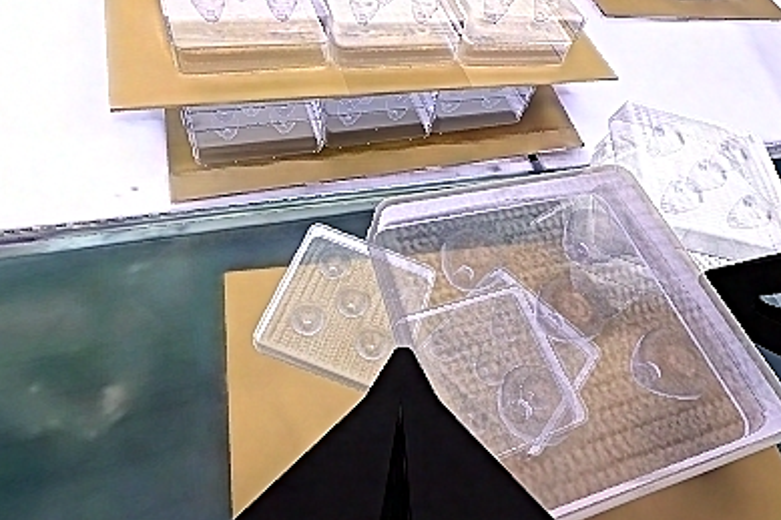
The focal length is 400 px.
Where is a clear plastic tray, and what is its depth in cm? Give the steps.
Pixel: (611, 386)
Edge pixels: (463, 187), (674, 483)
Apparent span = √((674 - 463)² + (483 - 187)²) = 364 px
True span ≈ 10.0 cm
Distance from the camera = focal length · true span / apparent span = 400 · 10.0 / 364 = 11.0 cm
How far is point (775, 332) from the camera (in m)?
0.12
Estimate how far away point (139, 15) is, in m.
0.28
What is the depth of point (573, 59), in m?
0.35
